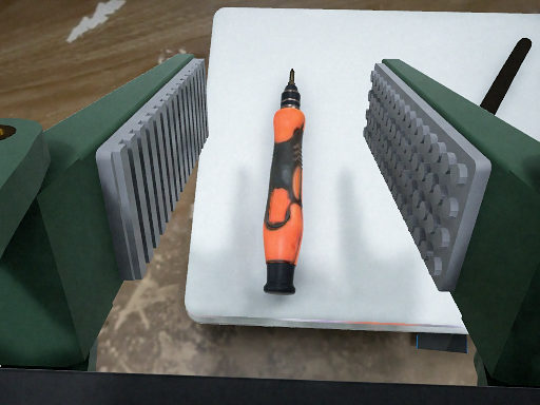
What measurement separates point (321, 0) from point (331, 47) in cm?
8.2

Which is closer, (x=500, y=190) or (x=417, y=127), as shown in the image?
(x=500, y=190)

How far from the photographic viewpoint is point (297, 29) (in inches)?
10.17

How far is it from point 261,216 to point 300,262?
0.032 m

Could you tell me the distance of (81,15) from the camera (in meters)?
0.309

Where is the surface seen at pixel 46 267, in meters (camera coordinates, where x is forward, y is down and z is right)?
(0.044, 0.007, -0.024)

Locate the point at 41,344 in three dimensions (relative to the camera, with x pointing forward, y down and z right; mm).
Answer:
(49, 17, -27)

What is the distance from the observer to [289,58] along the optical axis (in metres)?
0.252

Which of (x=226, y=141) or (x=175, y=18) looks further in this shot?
(x=175, y=18)

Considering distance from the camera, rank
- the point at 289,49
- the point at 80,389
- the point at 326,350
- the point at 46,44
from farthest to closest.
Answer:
the point at 46,44 → the point at 289,49 → the point at 326,350 → the point at 80,389

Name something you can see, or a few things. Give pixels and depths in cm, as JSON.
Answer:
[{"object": "thin black strip", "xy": [520, 51], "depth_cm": 24.8}]

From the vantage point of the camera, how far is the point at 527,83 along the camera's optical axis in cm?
24.4

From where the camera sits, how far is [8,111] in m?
0.281

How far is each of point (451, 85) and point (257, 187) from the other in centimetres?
13.0

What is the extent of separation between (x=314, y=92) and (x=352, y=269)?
0.106m

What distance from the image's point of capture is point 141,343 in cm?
22.9

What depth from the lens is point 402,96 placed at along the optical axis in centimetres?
8.5

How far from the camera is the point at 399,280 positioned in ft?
0.684
